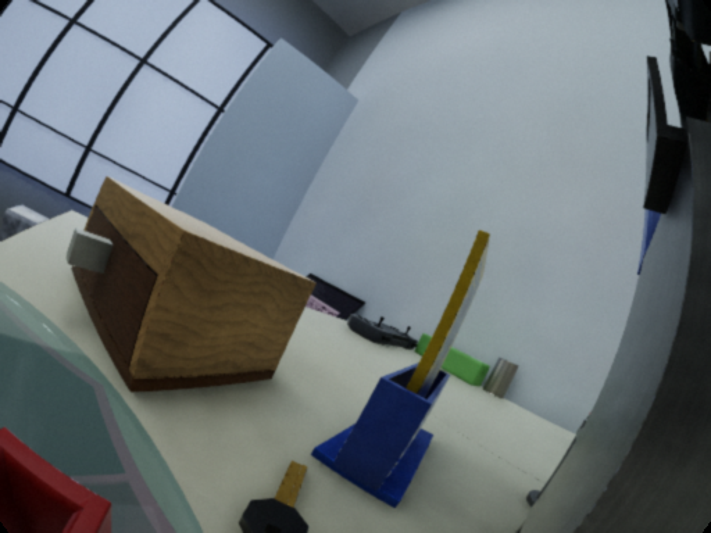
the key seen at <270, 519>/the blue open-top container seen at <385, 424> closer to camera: the key
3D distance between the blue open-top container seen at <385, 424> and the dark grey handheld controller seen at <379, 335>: 0.455m
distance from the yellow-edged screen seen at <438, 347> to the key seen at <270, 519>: 0.100m
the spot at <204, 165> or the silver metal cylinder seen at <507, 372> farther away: the spot at <204, 165>
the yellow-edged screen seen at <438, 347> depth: 0.132m
